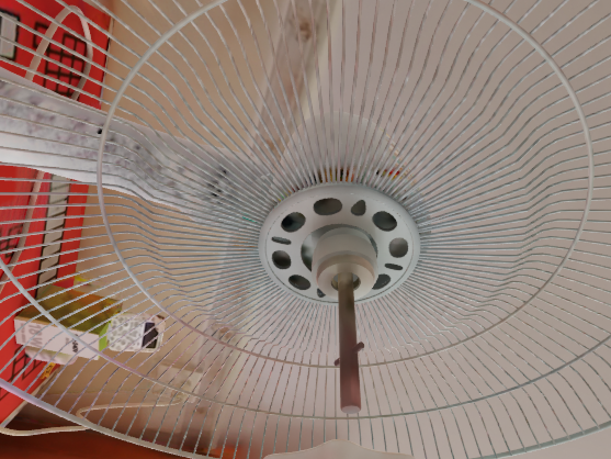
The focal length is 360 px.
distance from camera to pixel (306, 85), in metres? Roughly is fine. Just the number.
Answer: 0.15
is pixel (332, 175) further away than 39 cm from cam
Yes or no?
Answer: no
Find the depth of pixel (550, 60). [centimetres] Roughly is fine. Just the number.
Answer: 14
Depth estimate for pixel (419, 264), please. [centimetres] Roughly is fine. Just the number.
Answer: 22
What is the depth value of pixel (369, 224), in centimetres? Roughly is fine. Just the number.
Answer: 19
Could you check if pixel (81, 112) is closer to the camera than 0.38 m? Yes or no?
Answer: yes
